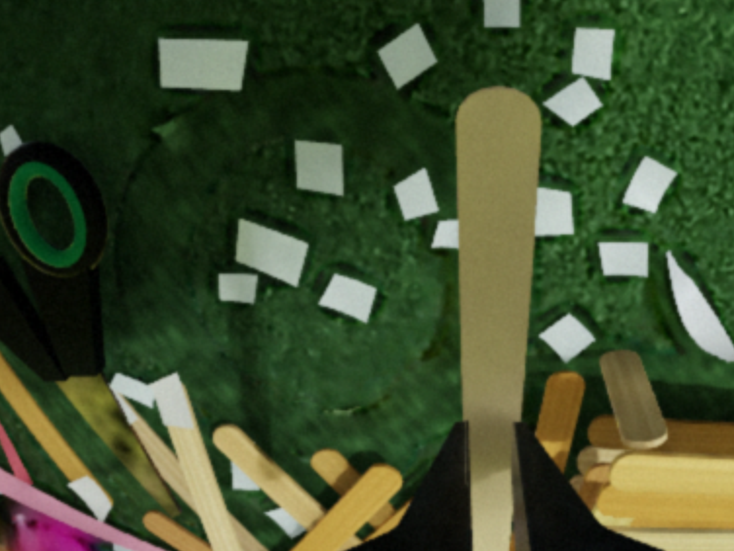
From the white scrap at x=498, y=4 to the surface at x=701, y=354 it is 99 millimeters.
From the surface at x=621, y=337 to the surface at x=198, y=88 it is 117 millimeters.
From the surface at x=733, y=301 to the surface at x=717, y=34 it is 65 millimeters.
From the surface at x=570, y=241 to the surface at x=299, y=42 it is 77 millimeters.
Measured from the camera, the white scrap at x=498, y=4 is 148 millimeters away.
